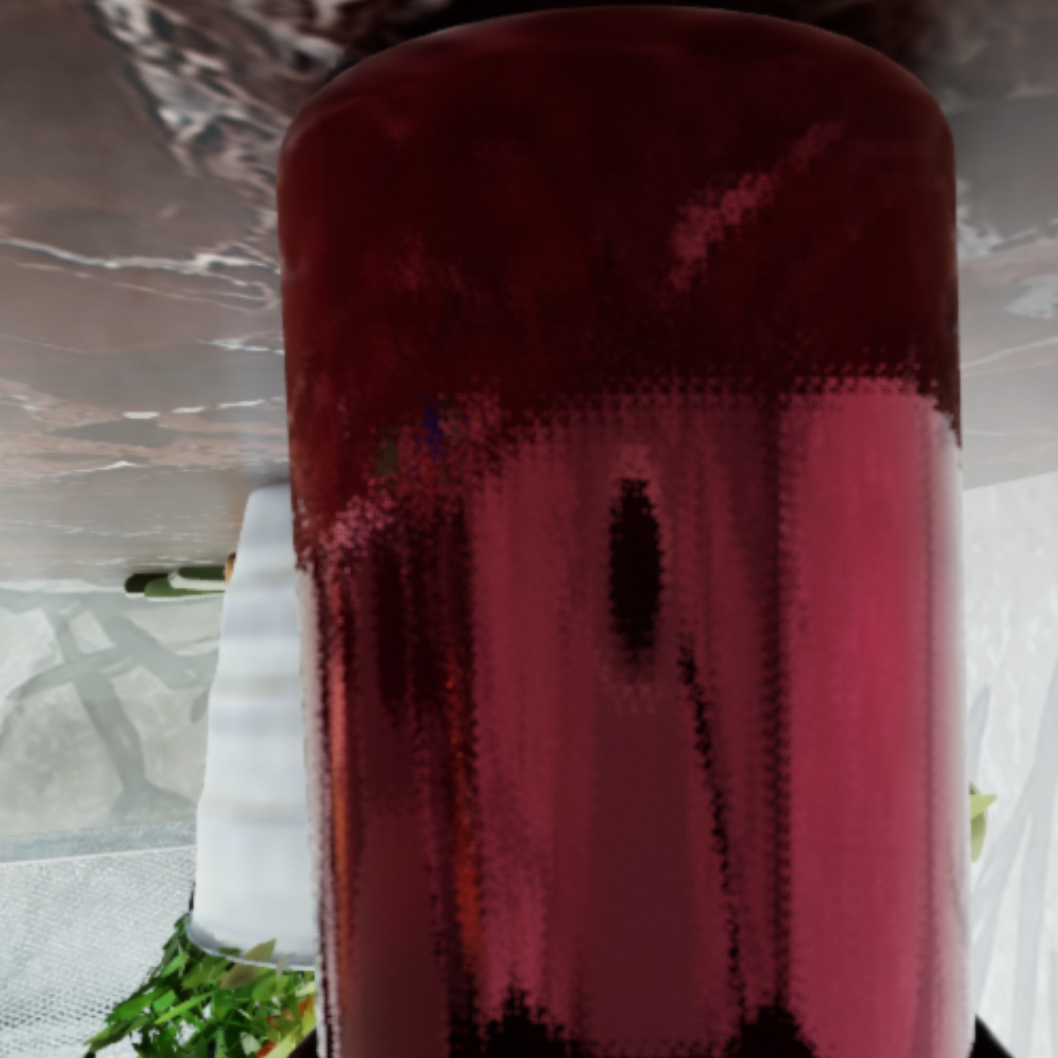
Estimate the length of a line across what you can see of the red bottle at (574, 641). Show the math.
Real span ~ 4.5 cm
Edge pixels: (297, 648), (966, 633)
Span in pixels = sqrt((966 - 297)**2 + (648 - 633)**2) = 669 px
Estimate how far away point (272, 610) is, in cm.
26.3
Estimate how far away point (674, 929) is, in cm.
6.1
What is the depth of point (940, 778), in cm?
7.0
